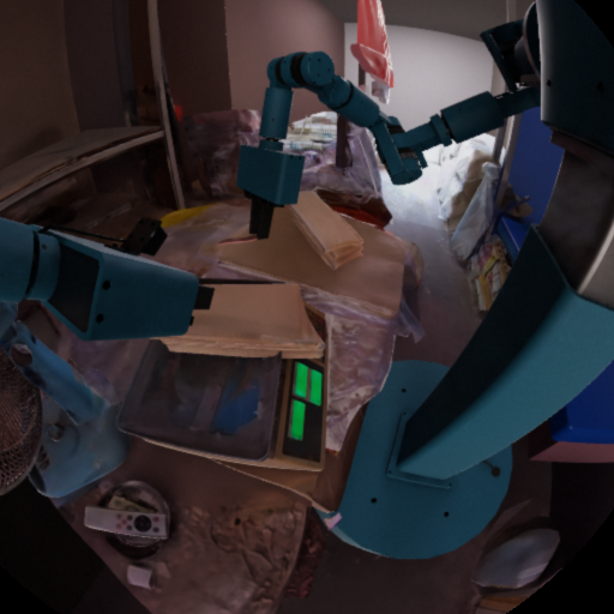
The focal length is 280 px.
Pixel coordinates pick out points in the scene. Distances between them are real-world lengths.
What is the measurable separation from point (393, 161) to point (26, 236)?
1.898 ft

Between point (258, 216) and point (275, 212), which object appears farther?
point (275, 212)

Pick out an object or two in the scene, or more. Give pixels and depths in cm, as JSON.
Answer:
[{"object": "blue electric fan", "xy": [70, 441], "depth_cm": 32.9}, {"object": "white remote control", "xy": [143, 519], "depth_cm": 29.5}]

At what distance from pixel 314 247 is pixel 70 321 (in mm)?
694

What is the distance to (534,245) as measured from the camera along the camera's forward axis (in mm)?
237

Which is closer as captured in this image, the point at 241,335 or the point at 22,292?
the point at 22,292

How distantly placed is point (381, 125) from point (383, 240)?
15.57 inches

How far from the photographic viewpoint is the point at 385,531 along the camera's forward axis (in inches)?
17.94

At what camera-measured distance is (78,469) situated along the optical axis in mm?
308

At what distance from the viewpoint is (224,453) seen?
314 millimetres

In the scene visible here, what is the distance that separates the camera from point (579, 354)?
0.624 ft

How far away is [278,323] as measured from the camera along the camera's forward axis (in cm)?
40.4

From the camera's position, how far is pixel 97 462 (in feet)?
1.080

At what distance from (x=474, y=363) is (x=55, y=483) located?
2.367ft

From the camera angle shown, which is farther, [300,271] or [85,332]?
[300,271]

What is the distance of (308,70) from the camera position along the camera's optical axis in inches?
11.10

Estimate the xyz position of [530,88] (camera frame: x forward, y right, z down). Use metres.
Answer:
(0.291, 0.454, -0.398)

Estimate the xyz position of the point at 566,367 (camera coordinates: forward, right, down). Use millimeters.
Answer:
(207, 285, 75)
